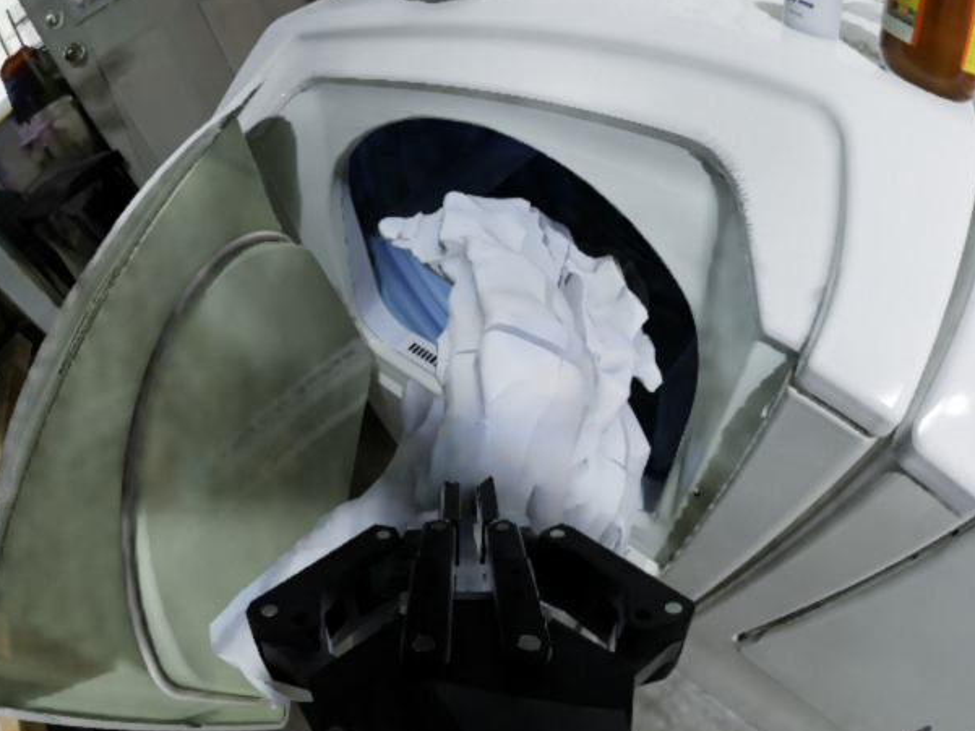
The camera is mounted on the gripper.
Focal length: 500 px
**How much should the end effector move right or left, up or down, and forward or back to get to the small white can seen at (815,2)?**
Go 21.5 cm to the right, 28.5 cm up and 7.6 cm forward.

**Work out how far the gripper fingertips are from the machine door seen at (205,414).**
About 24.1 cm straight-line.

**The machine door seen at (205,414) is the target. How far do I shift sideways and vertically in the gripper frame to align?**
In the gripper's frame, pointing the fingers straight at the machine door seen at (205,414) calls for a shift of 19.6 cm to the left and 1.7 cm down.

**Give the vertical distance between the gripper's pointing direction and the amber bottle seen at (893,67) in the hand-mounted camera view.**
Around 24.0 cm up, I think.

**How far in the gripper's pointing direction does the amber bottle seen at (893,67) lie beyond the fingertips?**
It's 3.8 cm.

